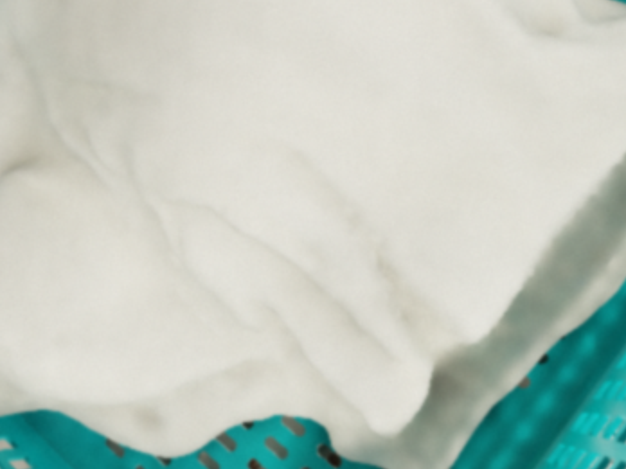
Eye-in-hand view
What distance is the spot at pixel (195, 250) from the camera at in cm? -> 24.9 centimetres
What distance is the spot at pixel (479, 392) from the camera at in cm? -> 25.6 centimetres
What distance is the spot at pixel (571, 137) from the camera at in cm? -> 23.4 centimetres
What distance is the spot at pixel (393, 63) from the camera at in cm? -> 22.4 centimetres
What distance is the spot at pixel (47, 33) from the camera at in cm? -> 24.7 centimetres
